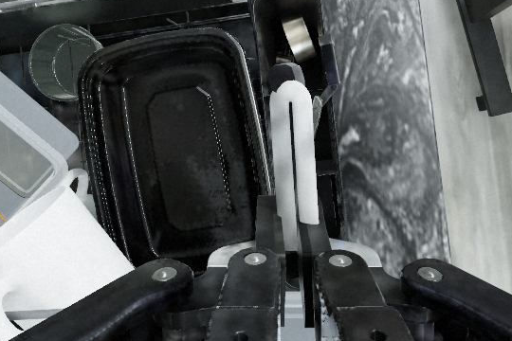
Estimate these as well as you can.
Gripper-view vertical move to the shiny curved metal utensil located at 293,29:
up
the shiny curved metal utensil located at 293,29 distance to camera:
0.439 m
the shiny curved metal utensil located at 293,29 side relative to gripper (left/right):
right
